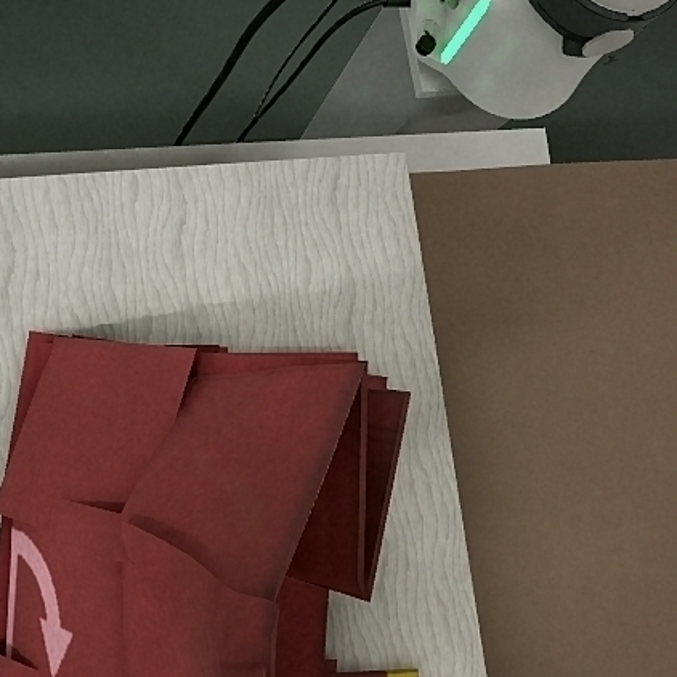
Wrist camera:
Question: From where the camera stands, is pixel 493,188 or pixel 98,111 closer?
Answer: pixel 493,188

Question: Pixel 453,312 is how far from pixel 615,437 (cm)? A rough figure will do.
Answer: About 15 centimetres, straight-line.

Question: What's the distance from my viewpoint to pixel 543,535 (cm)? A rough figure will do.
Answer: Pixel 543,535 sits about 49 centimetres away.

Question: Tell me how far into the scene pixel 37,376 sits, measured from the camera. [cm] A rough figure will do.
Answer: The camera is 30 centimetres from pixel 37,376.

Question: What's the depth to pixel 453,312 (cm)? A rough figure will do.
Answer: Somewhere near 49 centimetres.

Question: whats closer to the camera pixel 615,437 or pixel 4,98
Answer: Pixel 615,437 is the nearer one.

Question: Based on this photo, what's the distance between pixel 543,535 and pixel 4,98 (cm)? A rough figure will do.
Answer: About 108 centimetres, straight-line.

